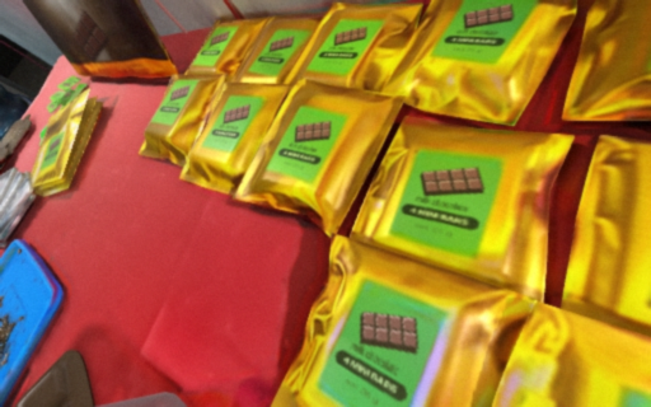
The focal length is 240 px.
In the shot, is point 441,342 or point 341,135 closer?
point 441,342

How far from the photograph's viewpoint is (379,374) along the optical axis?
9.9 centimetres

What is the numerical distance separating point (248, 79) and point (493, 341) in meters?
0.247

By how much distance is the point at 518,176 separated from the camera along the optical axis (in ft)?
0.356

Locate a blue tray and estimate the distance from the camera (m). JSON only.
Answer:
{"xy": [31, 300], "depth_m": 0.242}

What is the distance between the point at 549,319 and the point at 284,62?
230 mm

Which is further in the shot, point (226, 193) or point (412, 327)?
point (226, 193)

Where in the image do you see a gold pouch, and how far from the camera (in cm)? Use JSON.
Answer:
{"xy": [474, 214], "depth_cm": 11.0}

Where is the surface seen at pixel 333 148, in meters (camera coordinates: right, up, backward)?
(0.005, 0.033, -0.143)

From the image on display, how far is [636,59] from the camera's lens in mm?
105

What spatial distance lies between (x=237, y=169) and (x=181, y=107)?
107 millimetres

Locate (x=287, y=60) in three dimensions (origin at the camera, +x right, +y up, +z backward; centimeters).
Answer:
(-3.2, 12.1, -20.5)

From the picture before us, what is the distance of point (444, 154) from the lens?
12.5 centimetres

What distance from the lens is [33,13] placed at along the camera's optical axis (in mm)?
343

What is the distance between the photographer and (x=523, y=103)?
12.5 cm

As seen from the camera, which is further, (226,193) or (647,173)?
(226,193)

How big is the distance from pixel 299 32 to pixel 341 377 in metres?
0.250

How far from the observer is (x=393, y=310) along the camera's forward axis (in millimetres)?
105

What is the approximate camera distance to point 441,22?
15.3cm
